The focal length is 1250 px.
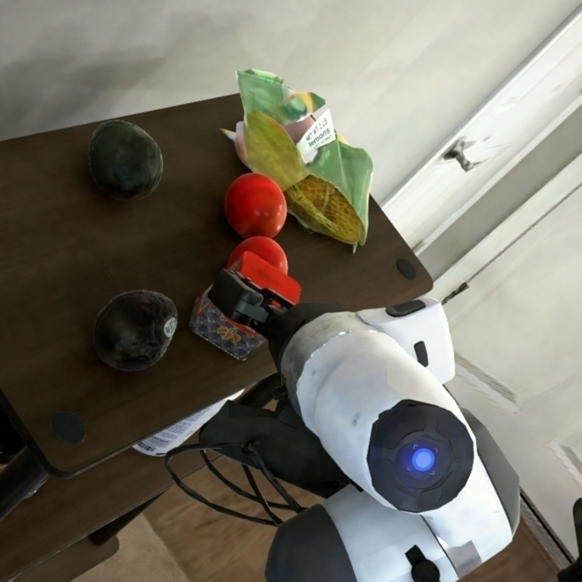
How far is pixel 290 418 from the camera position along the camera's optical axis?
0.936 m

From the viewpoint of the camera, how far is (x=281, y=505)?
3.384 ft

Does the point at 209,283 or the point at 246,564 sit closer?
the point at 209,283

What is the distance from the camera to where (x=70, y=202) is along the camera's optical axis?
1.120 metres

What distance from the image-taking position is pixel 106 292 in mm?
1084

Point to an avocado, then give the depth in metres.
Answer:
(111, 154), 1.116 metres

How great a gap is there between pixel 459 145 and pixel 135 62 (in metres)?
1.463

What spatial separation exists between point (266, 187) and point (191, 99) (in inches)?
17.70

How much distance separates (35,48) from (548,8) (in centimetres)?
131.1

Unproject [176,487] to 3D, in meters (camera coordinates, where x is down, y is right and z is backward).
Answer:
(0.468, -0.273, -2.980)

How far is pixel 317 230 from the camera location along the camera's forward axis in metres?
1.308

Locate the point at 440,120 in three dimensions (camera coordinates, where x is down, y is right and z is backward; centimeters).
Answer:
(-34.3, 30.0, -251.0)

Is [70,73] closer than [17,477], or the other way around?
[17,477]

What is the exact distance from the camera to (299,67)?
177.3cm

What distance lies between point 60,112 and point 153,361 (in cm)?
50.0

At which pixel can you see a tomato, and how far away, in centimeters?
[246,198], 120.9 centimeters

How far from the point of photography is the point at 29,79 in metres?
1.304

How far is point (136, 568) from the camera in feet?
9.042

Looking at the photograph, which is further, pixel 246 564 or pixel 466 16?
pixel 246 564
